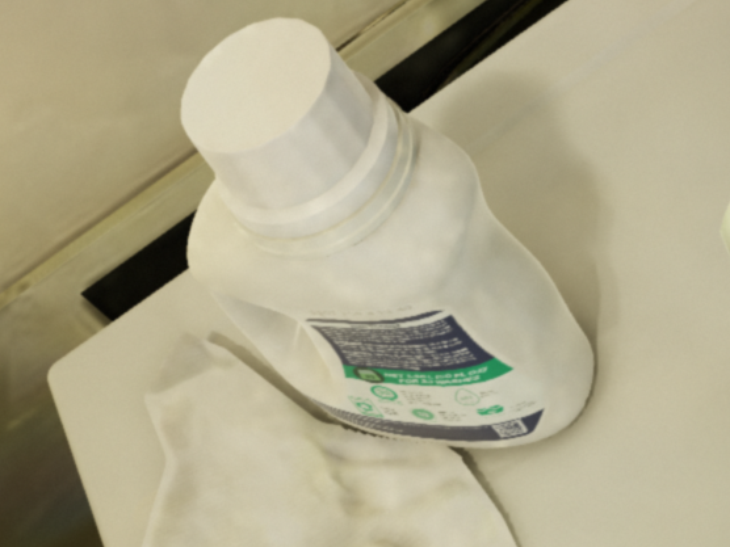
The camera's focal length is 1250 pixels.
Given the spot at (579, 483) and the spot at (376, 200), the farther one from the lens is the spot at (579, 483).
From the lens, the spot at (592, 470) is about 53.8 centimeters away.
The small white laundry bottle at (448, 348) sits 48.6 centimeters from the camera.
In this image, the depth of the spot at (25, 383) is roughly 84.4 centimeters.
From the lens, the spot at (474, 104) is about 66.4 centimeters away.
The spot at (687, 99) lies at roughly 61.4 centimeters from the camera.
